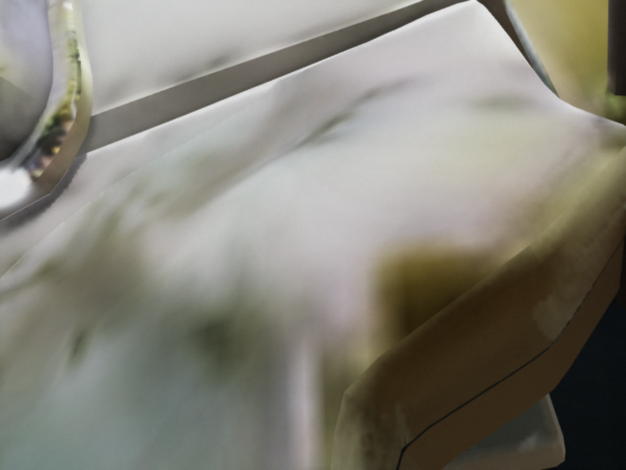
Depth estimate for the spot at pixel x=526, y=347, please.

9.8 cm.

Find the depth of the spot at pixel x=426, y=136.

10.3 cm.

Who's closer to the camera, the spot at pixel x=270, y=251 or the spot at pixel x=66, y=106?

The spot at pixel x=270, y=251.

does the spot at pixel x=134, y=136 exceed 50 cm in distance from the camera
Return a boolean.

False

